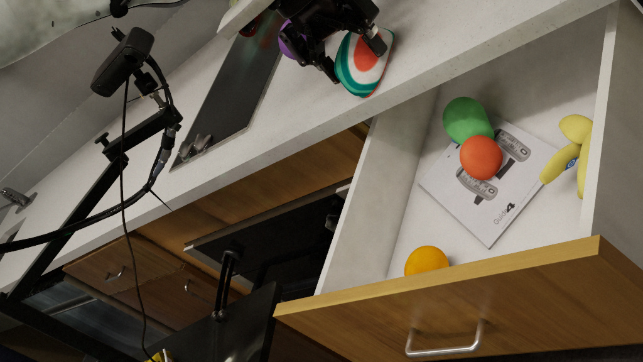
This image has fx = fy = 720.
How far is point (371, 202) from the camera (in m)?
0.991
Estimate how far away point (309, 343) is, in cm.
186.8
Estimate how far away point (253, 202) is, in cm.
135.1
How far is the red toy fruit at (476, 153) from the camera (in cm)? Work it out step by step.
Actual span: about 5.6 cm
Endpoints: (464, 141), (496, 173)
Apparent span = sqrt((496 - 464)^2 + (173 - 141)^2) = 45 px
Depth = focal length * actual span / apparent span = 720 * 5.6 / 45 = 89.6 cm
